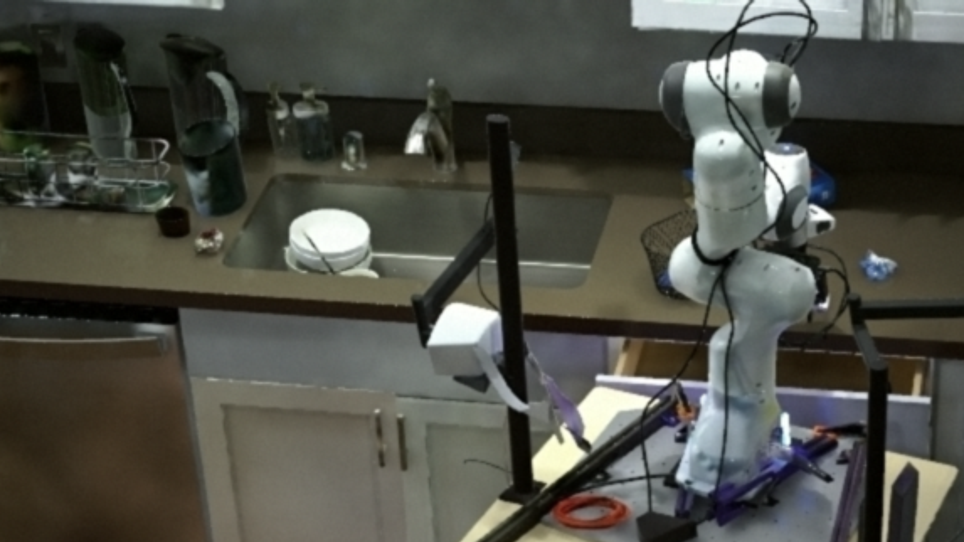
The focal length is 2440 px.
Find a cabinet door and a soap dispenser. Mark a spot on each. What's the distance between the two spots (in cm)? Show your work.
Cabinet door: at (275, 443), depth ≈ 485.2 cm
Soap dispenser: at (310, 130), depth ≈ 503.7 cm
Offset in the image plane ≈ 64.3 cm
Depth offset = 503.7 − 485.2 = 18.5 cm
Total distance = √(offset in the image plane² + depth offset²) = √(64.3² + 18.5²) = 66.9 cm
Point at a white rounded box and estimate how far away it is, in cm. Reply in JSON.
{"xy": [468, 342], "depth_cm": 397.1}
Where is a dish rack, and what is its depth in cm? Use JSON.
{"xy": [137, 197], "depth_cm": 498.8}
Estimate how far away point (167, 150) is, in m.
5.16
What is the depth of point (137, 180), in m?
4.89
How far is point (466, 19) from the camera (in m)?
4.95
